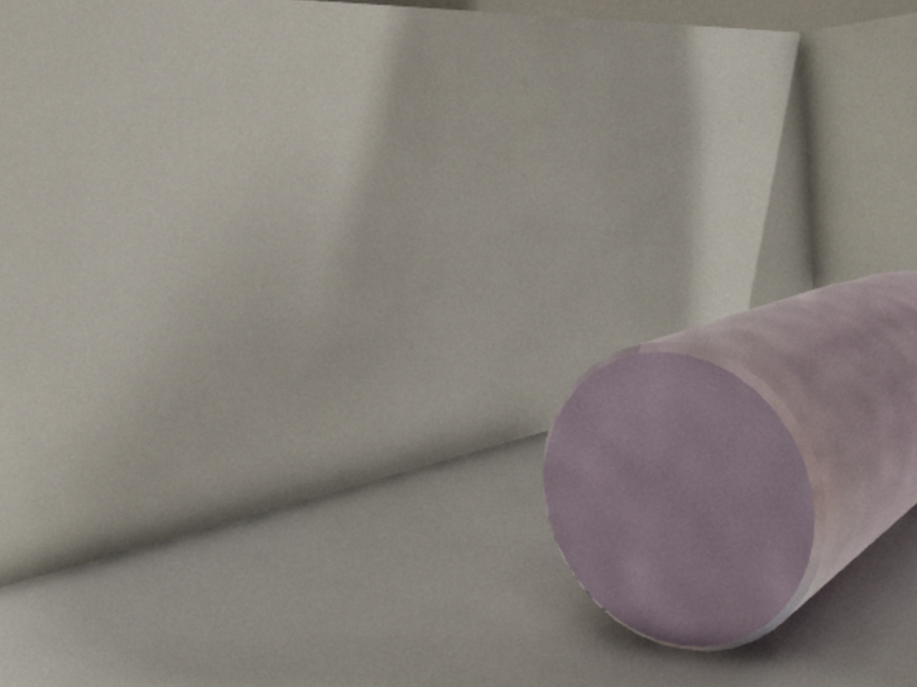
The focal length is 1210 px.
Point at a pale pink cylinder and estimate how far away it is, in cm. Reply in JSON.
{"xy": [775, 444], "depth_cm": 13.6}
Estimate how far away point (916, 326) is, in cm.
18.0
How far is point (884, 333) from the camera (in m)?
0.170
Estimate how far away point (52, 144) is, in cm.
20.0
